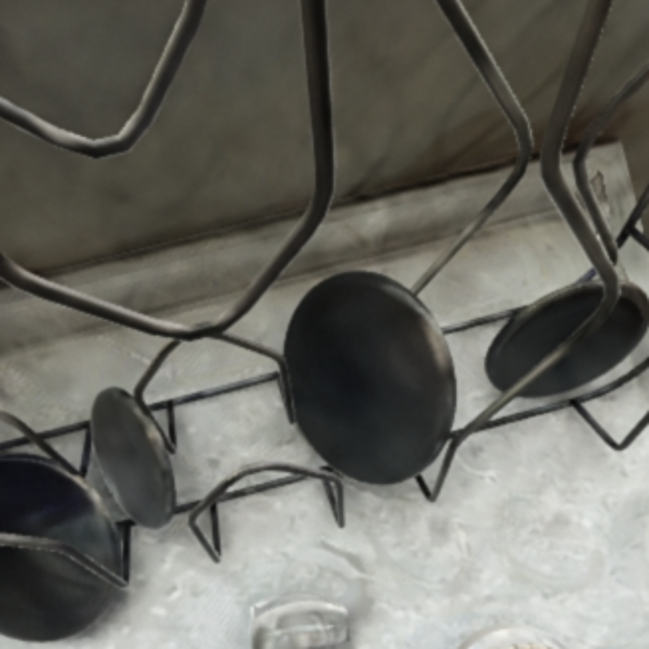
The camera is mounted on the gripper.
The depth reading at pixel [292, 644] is 0.160 metres.
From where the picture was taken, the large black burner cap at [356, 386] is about 0.187 metres away.
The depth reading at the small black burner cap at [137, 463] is 0.170 metres.
